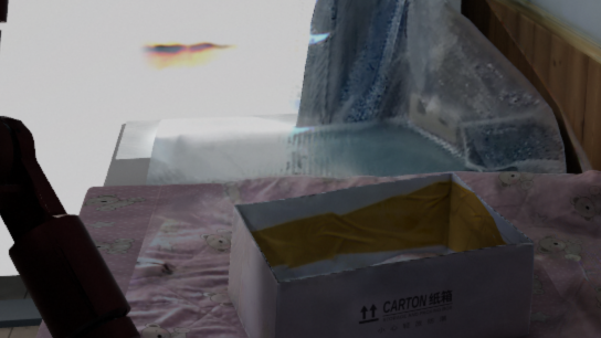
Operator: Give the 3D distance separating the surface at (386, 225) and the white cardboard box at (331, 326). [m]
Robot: 0.27 meters
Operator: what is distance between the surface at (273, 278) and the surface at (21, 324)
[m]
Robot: 1.47 meters
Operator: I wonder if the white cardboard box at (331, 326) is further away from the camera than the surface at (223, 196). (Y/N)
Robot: N
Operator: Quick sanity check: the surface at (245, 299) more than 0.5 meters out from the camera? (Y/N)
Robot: Y
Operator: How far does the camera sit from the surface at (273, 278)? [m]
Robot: 1.04 meters
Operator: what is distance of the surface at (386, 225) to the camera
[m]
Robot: 1.30 meters
